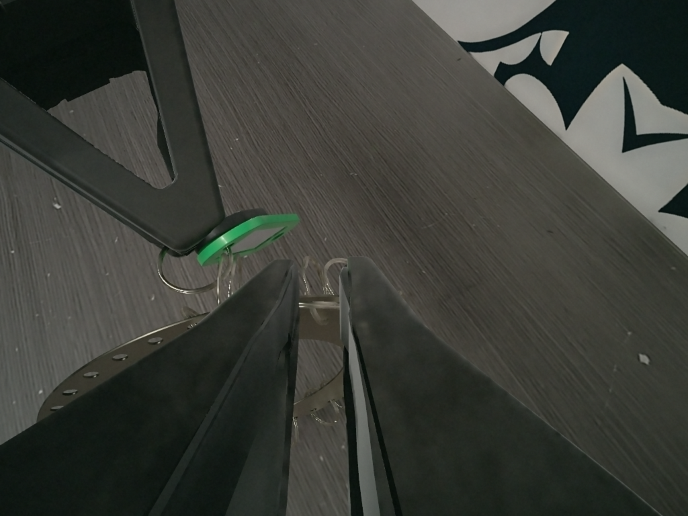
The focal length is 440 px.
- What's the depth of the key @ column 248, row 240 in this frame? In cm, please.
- The key @ column 248, row 240 sits about 13.0 cm away.
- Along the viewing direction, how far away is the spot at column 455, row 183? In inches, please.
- It's 15.5 in away.
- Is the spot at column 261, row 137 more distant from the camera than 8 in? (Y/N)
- Y
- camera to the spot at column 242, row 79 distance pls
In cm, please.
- Its depth is about 45.4 cm.
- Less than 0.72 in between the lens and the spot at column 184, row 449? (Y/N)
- N
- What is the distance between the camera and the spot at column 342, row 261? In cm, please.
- Roughly 15.8 cm.
